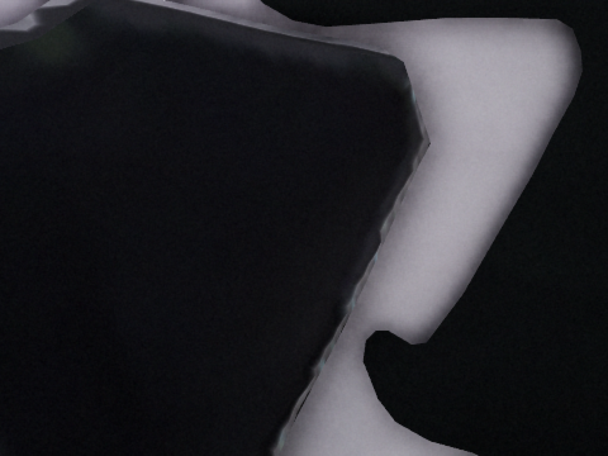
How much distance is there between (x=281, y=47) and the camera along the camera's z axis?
107 millimetres

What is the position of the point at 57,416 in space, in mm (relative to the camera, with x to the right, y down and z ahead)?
(-30, 23, 116)

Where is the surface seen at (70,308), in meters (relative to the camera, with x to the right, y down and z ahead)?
(-0.028, 0.009, 0.113)

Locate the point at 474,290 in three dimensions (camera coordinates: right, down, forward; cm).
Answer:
(2.0, 0.7, 11.5)

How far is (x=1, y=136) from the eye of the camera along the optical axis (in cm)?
10.9

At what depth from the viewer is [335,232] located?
0.359ft

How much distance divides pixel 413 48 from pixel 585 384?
0.044m

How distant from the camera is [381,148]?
0.107 m

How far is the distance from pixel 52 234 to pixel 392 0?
4.7 cm

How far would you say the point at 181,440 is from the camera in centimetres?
11.5

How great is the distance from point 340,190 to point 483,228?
0.064 ft

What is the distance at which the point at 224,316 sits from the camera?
11.1cm

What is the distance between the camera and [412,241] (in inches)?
4.60

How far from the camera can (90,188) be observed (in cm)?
10.9

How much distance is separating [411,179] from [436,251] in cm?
1.2

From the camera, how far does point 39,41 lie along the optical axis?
109 millimetres

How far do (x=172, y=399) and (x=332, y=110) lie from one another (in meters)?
0.039
